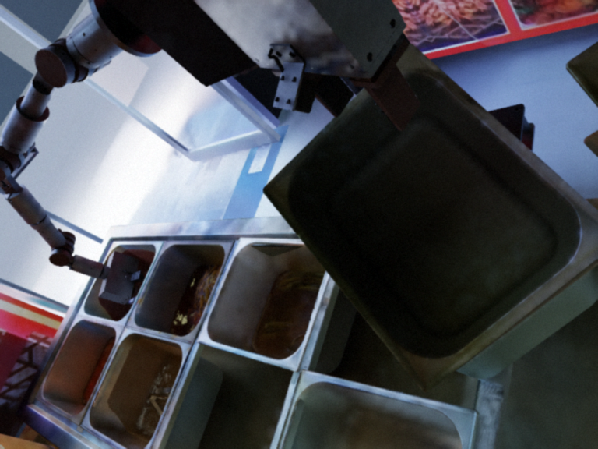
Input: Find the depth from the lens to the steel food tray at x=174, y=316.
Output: about 55.7 inches
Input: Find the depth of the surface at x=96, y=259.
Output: about 65.0 inches
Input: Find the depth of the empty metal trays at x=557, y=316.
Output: about 23.4 inches
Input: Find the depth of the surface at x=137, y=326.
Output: about 51.1 inches
